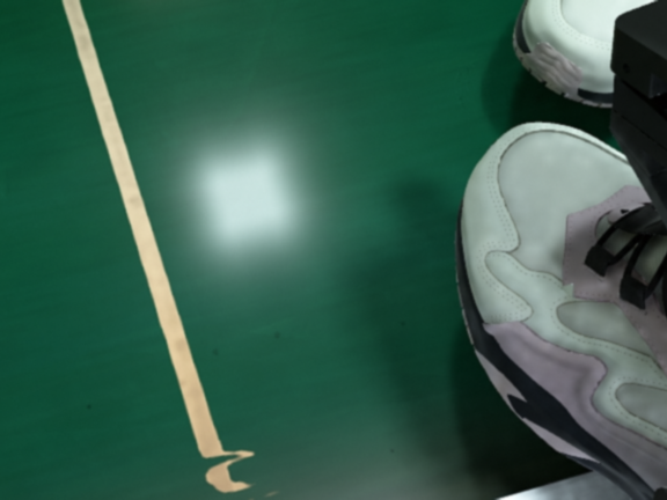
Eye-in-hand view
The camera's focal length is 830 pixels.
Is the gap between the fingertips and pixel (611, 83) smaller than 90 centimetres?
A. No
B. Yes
B
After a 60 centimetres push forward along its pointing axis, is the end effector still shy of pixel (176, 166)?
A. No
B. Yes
A
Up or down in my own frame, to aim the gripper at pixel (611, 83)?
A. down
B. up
A
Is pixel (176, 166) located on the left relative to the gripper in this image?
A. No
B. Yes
B
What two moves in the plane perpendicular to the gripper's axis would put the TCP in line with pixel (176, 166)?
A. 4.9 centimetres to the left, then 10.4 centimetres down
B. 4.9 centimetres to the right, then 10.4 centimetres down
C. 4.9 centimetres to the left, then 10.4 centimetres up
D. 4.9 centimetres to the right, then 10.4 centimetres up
A
